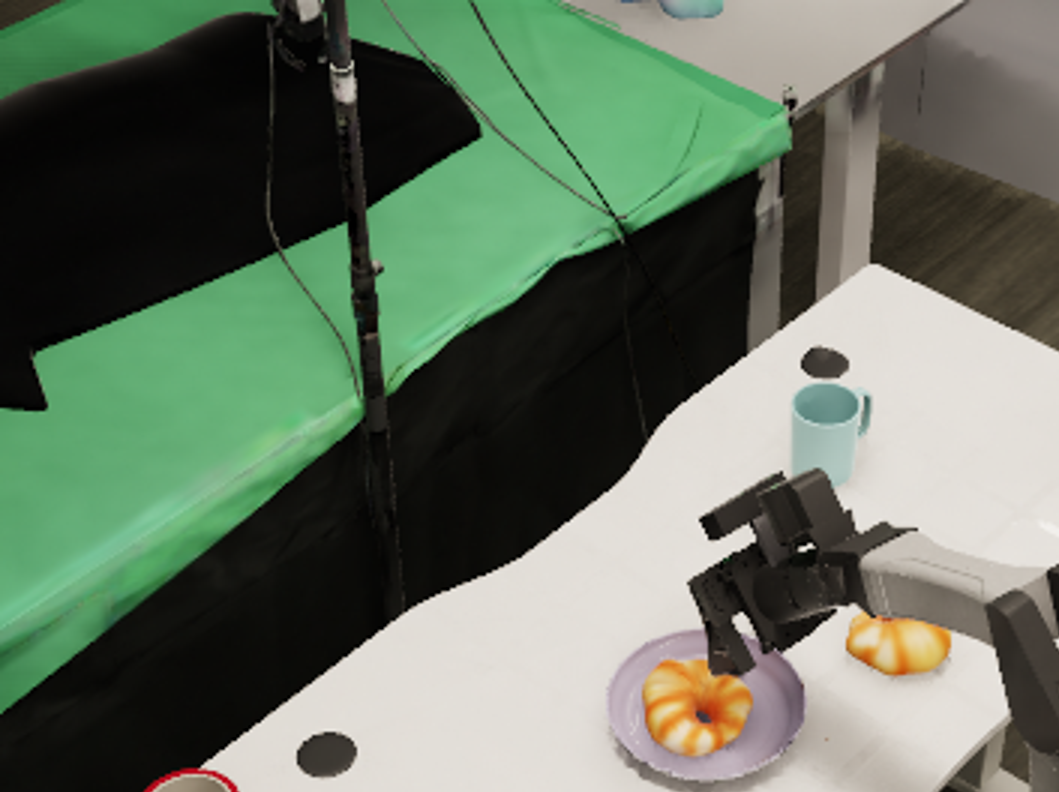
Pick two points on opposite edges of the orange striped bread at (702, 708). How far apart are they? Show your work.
Actual size ≈ 10.7 cm
Opposite edges: (645, 708), (753, 708)
Size in the image = 753 − 645 = 108 px
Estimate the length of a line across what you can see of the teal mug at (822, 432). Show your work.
Actual size ≈ 7.6 cm
Opposite edges: (789, 426), (857, 439)
Size in the image = √((857 − 789)² + (439 − 426)²) = 69 px
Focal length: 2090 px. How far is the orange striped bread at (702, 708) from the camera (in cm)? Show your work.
Distance = focal length × actual size / size in the image = 2090 × 10.7 / 108 = 207.1 cm
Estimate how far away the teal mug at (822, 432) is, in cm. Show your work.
Distance = focal length × actual size / size in the image = 2090 × 7.6 / 69 = 230.2 cm
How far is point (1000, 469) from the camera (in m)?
2.352
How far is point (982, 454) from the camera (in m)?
2.370
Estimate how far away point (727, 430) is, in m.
2.386
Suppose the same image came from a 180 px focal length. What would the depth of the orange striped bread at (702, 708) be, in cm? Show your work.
Distance = focal length × actual size / size in the image = 180 × 10.7 / 108 = 17.8 cm
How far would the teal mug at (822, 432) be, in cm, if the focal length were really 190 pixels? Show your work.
Distance = focal length × actual size / size in the image = 190 × 7.6 / 69 = 20.9 cm
